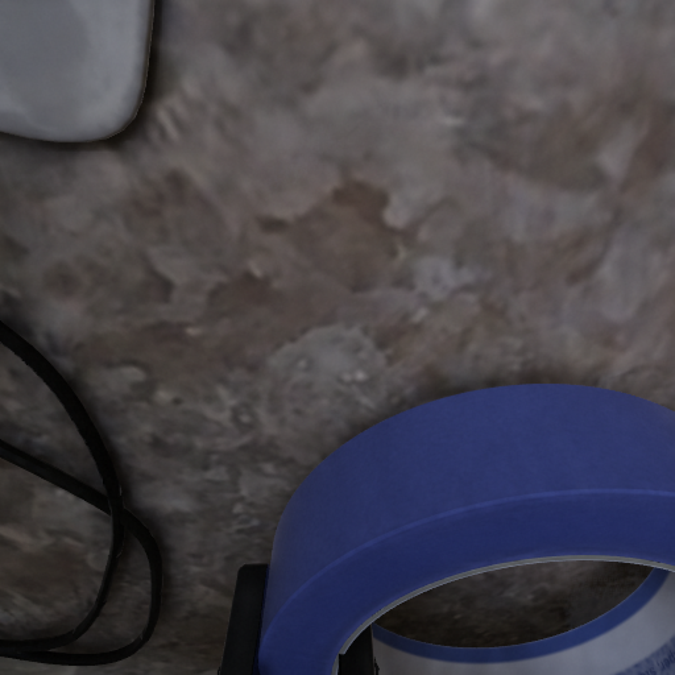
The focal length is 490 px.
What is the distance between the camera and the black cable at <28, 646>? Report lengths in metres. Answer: That's 0.162 metres.
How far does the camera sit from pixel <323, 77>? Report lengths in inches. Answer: 3.2 inches from the camera.
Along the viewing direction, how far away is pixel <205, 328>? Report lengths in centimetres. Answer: Its depth is about 10.7 centimetres.
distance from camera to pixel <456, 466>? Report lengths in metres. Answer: 0.078 metres from the camera.
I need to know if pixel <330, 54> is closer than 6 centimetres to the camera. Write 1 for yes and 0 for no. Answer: 0
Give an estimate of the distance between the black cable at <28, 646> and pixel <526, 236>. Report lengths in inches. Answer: Roughly 7.7 inches.
